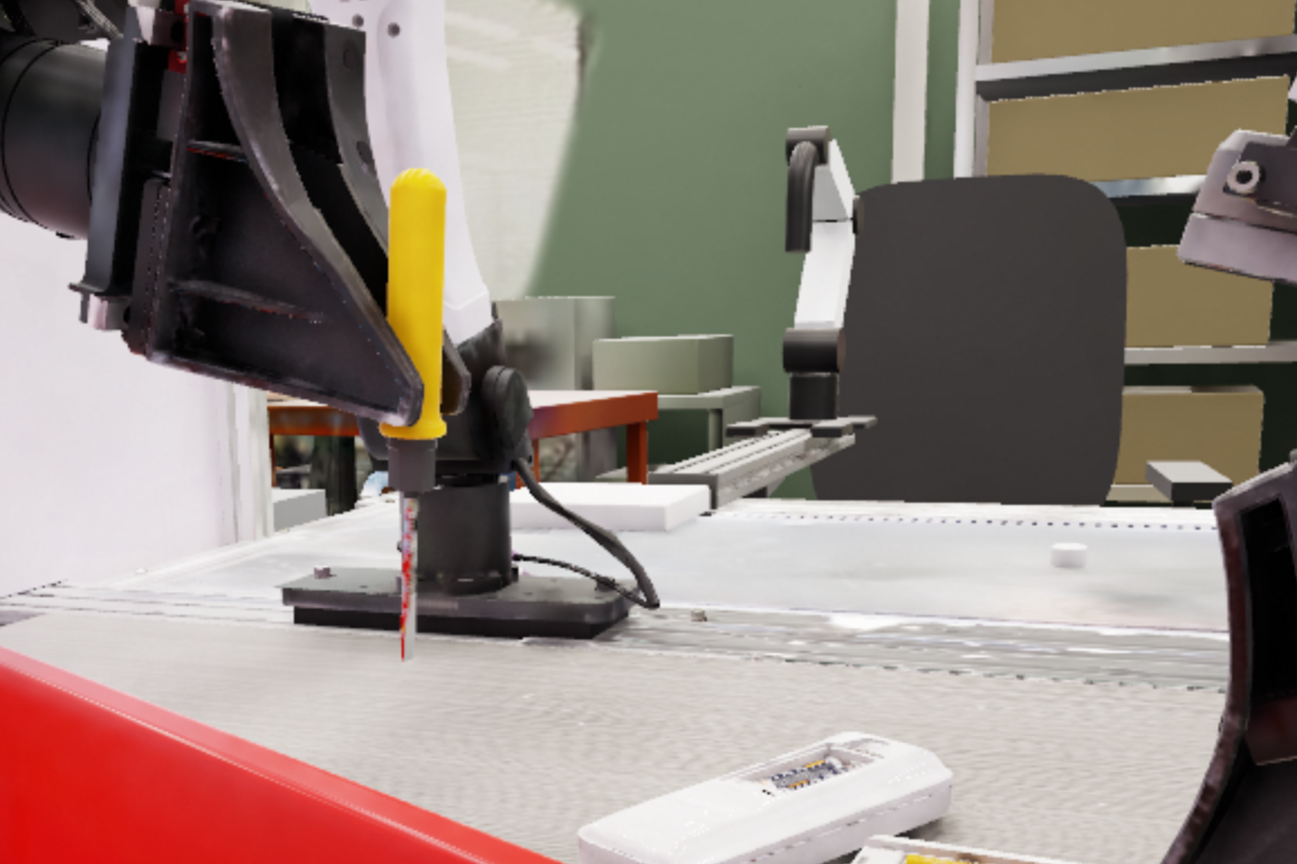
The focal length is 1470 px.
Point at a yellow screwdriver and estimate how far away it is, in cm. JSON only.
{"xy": [405, 474], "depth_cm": 42.5}
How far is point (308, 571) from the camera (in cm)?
102.1
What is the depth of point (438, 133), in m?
0.73
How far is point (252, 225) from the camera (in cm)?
42.3
